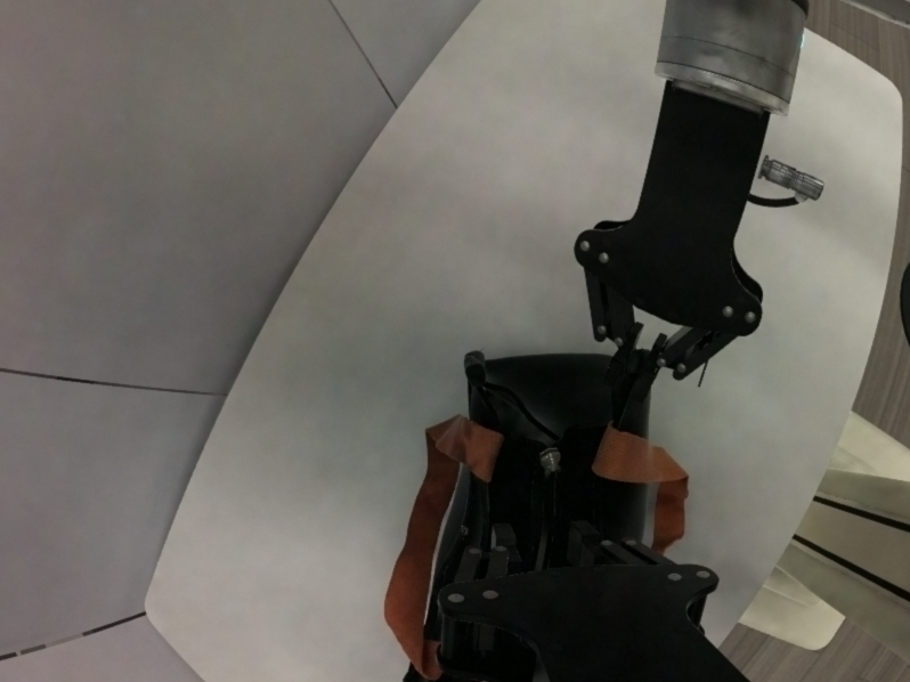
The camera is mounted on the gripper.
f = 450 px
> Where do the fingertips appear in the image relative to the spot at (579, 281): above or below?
Below.
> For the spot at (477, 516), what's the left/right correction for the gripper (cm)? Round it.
Left 2 centimetres.
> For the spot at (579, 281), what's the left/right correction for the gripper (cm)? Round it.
Right 9 centimetres.
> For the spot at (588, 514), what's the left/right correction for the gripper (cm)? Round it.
Right 4 centimetres.
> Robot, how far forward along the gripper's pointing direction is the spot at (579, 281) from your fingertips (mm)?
Around 209 millimetres.
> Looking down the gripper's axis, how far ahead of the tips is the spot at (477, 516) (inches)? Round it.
Around 2 inches.
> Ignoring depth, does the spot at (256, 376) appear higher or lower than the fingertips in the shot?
Higher.
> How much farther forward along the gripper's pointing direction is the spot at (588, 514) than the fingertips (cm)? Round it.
Around 4 centimetres.
